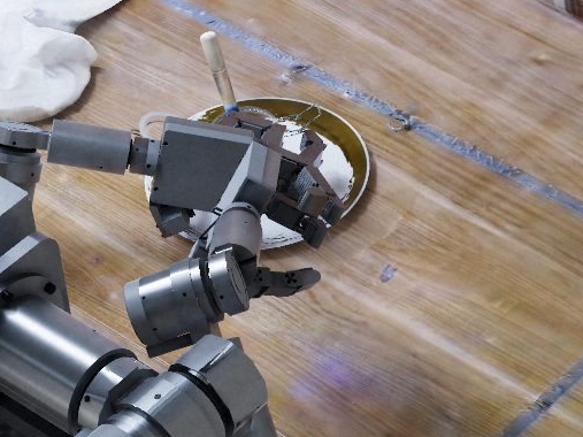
what depth is the spot at (309, 424) at
(Unit: feet) 12.7 ft
is the camera less than 20 ft away from the white cloth at (30, 12)
Write 1 for yes and 0 for no. 1
Could you estimate how far the spot at (380, 159) is from the camera (feet)? 13.6 ft
Please give distance of the white cloth at (30, 12) from the spot at (317, 200). (Unit: feet) 2.5 ft
How far does the spot at (505, 409) lie from the point of view of this shot (feet)? 12.6 ft
Which is the far one, the spot at (317, 200) or the spot at (363, 60)? the spot at (363, 60)
what is distance of the spot at (192, 237) to the camera
(Unit: feet) 13.3 ft
Range to the spot at (500, 296) (feet)? 13.0 ft
